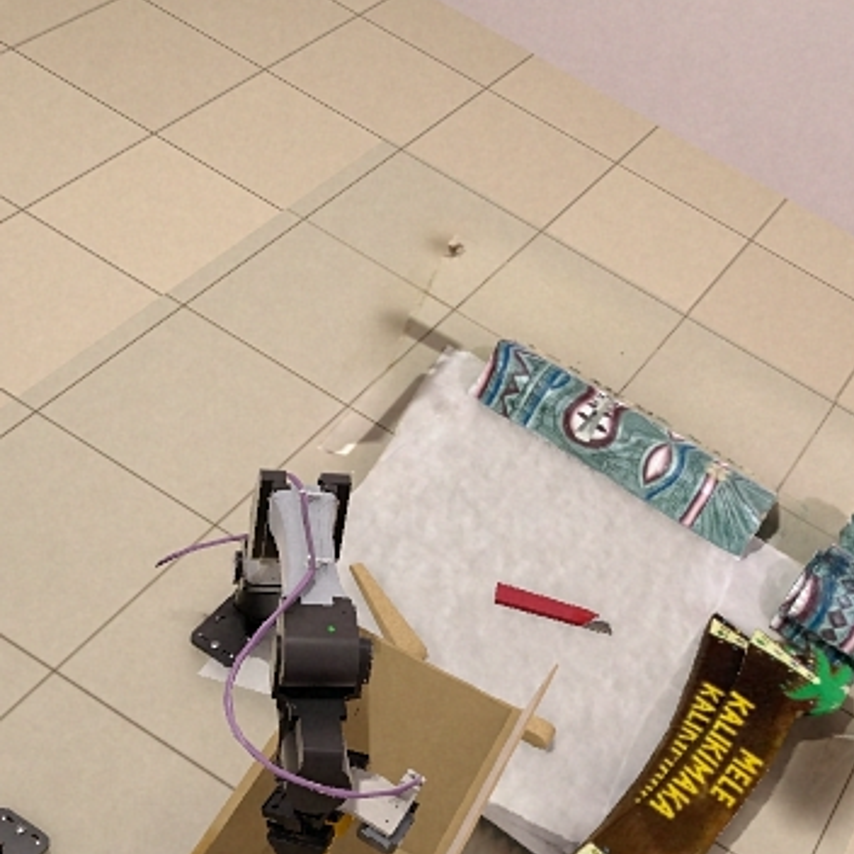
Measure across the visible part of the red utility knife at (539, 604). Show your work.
Real size ≈ 16.6 cm
Opposite edges: (494, 592), (608, 623)
Size in pixels = √((608 - 494)² + (623 - 592)²) = 118 px
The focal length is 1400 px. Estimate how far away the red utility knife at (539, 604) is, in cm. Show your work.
Distance = focal length × real size / size in pixels = 1400 × 16.6 / 118 = 196.9 cm
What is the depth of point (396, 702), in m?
1.615
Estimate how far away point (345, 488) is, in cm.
142.5
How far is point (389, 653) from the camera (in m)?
1.600
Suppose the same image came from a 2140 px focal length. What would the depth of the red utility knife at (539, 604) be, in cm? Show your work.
Distance = focal length × real size / size in pixels = 2140 × 16.6 / 118 = 301.1 cm
